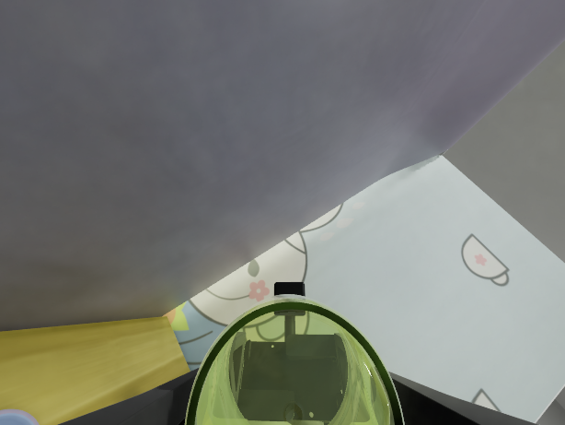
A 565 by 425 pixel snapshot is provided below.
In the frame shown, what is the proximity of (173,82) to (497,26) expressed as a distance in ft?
1.407

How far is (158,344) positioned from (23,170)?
0.434 meters

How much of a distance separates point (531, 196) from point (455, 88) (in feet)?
5.038

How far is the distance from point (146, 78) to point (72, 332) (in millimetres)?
345

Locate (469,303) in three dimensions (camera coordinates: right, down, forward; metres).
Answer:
(0.484, 0.236, 0.554)

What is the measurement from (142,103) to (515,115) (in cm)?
179.3

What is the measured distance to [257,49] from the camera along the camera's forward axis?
0.135 meters

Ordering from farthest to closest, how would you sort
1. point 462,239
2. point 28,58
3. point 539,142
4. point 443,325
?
1. point 539,142
2. point 462,239
3. point 443,325
4. point 28,58

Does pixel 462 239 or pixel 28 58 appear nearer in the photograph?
pixel 28 58

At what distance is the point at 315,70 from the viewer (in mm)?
174

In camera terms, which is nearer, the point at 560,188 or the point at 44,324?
the point at 44,324

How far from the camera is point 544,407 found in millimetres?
477

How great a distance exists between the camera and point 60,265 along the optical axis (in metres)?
0.186

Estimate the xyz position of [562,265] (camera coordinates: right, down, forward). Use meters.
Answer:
(0.776, 0.148, 0.595)

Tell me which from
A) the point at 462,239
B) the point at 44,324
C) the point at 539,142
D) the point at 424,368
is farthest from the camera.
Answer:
the point at 539,142

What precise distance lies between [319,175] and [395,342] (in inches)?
18.16

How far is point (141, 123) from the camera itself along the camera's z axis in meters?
0.131

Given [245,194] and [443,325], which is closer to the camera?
[245,194]

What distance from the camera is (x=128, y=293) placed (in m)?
0.303

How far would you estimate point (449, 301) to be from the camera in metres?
0.554

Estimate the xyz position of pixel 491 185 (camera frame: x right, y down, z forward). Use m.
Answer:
(1.428, -0.183, 1.462)

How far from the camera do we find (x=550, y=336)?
0.529 meters

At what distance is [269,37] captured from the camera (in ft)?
0.437
